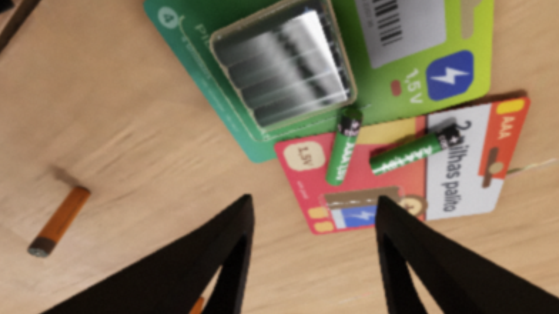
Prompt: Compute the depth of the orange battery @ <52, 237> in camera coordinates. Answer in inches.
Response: 6.8 in

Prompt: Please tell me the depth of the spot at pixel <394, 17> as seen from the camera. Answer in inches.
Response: 4.5 in

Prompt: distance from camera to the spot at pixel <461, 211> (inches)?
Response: 7.1 in

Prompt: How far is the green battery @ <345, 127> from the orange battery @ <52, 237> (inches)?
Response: 6.5 in

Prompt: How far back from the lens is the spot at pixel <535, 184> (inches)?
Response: 6.6 in

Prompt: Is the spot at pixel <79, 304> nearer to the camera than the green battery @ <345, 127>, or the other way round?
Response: the spot at pixel <79, 304>

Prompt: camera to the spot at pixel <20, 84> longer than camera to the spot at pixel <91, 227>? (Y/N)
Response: N

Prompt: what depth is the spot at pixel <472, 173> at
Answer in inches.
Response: 6.2 in

